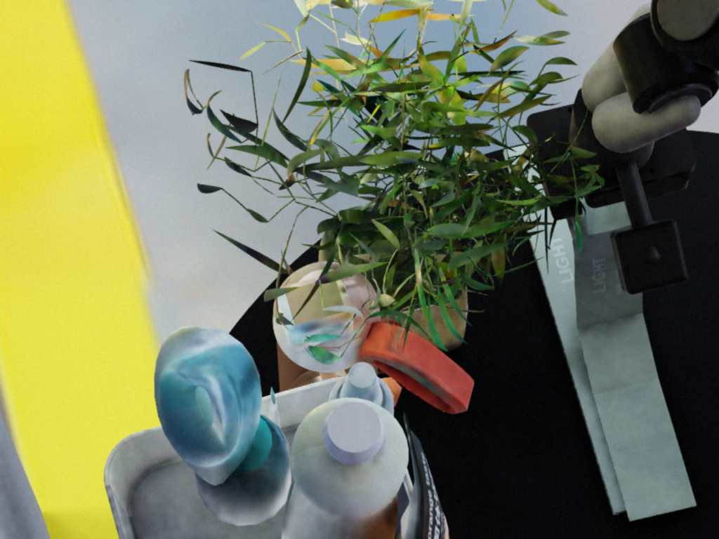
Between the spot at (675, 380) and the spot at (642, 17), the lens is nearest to the spot at (642, 17).
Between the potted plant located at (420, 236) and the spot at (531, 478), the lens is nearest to the potted plant located at (420, 236).
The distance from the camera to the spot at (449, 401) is 5.3ft.
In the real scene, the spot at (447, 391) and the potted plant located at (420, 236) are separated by 0.5ft, point to point.
